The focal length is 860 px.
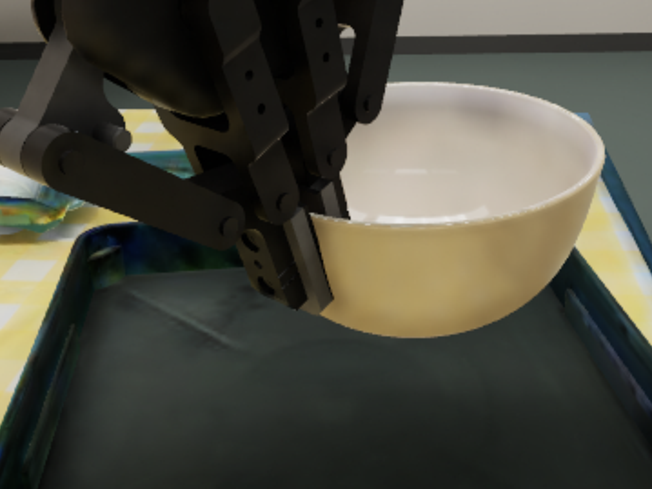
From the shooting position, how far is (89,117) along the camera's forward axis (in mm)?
172

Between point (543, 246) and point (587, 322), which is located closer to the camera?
point (543, 246)

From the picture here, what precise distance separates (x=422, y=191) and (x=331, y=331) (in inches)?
6.24

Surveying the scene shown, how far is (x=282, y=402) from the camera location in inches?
16.27

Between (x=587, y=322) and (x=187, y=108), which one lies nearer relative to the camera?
(x=187, y=108)

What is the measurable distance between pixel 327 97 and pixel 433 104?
0.12m

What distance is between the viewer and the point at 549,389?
41.4cm

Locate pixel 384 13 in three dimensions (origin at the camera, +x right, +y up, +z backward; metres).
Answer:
(0.015, 0.061, -0.222)

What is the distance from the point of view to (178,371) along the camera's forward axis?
0.44m

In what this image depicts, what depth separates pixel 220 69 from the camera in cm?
17.9

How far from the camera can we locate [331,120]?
8.60 inches

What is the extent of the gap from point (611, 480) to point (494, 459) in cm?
4.7

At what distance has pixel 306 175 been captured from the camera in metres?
0.23

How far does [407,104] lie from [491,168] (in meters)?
0.04

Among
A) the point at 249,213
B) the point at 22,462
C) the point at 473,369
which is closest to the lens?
the point at 249,213

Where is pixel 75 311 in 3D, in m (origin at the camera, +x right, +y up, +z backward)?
(-0.135, -0.036, -0.463)

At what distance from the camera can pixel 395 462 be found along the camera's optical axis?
0.38 m
